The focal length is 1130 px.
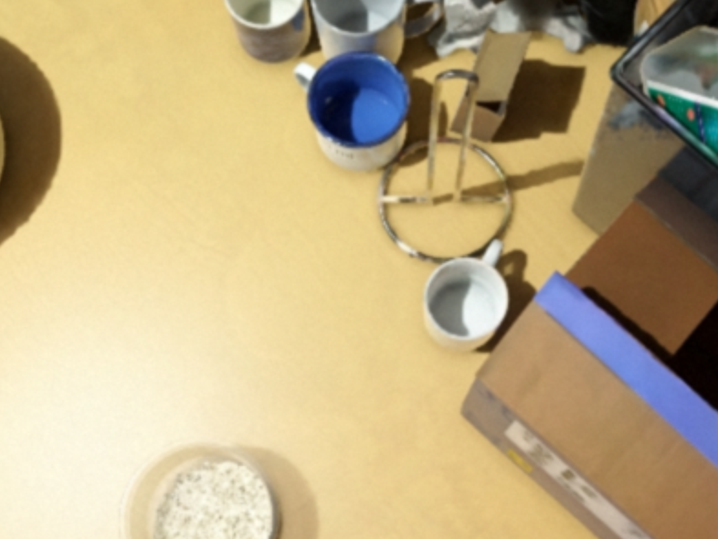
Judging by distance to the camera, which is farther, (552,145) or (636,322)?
(552,145)

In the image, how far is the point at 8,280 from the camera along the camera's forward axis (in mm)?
1129

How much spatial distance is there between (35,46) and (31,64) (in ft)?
0.068

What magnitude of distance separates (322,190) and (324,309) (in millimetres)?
122

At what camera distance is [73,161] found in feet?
3.791

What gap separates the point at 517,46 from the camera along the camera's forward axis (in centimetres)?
102.5

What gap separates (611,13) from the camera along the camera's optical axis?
1.106 meters

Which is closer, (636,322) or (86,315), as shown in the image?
(636,322)

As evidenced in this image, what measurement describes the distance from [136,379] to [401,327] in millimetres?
260

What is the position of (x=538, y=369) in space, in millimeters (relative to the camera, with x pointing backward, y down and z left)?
(-807, 72, -129)

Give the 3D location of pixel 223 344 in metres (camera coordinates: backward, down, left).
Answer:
(-1.107, 0.073, 0.131)

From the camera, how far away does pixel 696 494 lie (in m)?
0.774

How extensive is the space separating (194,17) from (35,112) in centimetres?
19.0

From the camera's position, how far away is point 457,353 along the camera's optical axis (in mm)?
1098

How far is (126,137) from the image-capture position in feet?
3.805

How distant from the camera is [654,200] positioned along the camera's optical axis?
0.792 metres

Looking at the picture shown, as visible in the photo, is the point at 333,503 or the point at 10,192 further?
the point at 10,192
